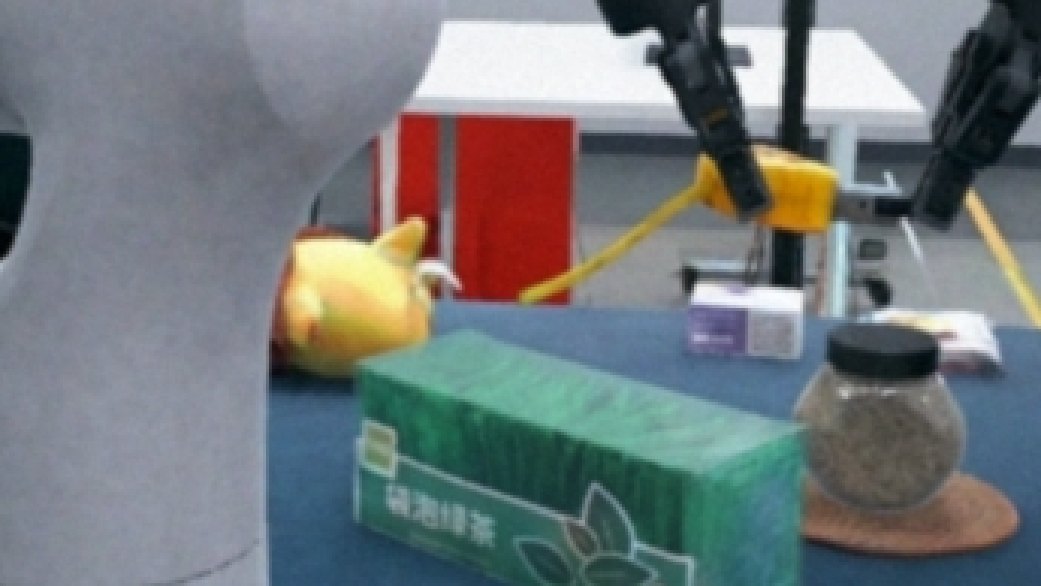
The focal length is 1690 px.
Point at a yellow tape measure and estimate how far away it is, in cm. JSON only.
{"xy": [804, 206], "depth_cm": 94.7}
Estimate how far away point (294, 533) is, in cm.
96.0
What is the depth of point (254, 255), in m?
0.531
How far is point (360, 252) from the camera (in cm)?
124.4
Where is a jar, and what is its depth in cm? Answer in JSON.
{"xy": [903, 442], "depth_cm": 96.2}
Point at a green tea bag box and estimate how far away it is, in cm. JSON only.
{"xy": [595, 539], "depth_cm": 84.8}
